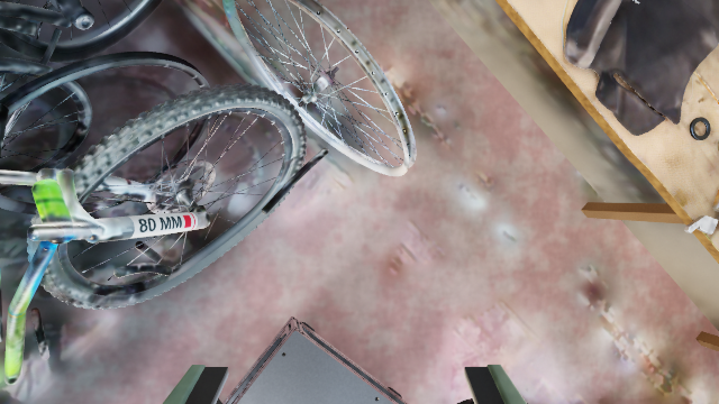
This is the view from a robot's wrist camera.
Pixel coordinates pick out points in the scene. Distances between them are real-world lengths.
Query: How far is pixel (x=627, y=100) located from pixel (x=627, y=3)?
Result: They're about 11.9 cm apart.
Query: How far is pixel (x=706, y=47) located from pixel (x=717, y=236)?
Result: They're about 24.8 cm apart.
Query: How far is pixel (x=715, y=166) located from pixel (x=556, y=3)?
Result: They're about 30.7 cm apart.
